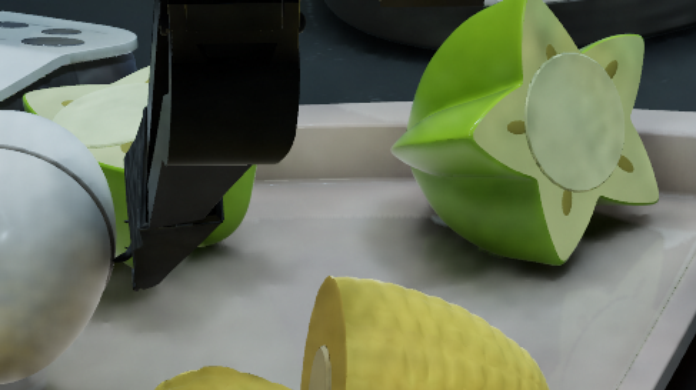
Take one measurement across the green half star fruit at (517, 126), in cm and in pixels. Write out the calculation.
True span ≈ 4.8 cm
Endpoints: (416, 90), (654, 176)
Span in the image = √((654 − 416)² + (176 − 90)²) = 253 px
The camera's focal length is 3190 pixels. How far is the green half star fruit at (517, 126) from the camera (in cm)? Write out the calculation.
Distance from the camera = focal length × true span / span in the image = 3190 × 4.8 / 253 = 60.5 cm
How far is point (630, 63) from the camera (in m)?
0.60
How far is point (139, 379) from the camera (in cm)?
56.9
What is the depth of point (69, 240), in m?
0.52
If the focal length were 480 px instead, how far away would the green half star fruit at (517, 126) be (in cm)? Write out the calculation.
Distance from the camera = focal length × true span / span in the image = 480 × 4.8 / 253 = 9.1 cm
